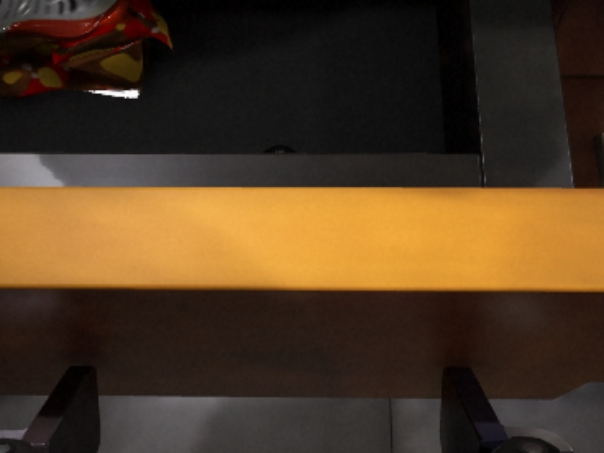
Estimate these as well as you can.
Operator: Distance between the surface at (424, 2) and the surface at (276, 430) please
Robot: 79.8 cm
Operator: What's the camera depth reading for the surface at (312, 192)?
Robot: 13.3 cm
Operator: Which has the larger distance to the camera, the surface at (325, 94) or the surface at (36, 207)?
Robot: the surface at (325, 94)
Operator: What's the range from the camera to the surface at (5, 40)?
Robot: 20.0 cm
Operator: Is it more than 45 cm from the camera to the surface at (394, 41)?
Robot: no
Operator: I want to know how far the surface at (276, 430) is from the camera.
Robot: 96.2 cm
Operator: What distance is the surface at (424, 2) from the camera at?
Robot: 23.8 cm
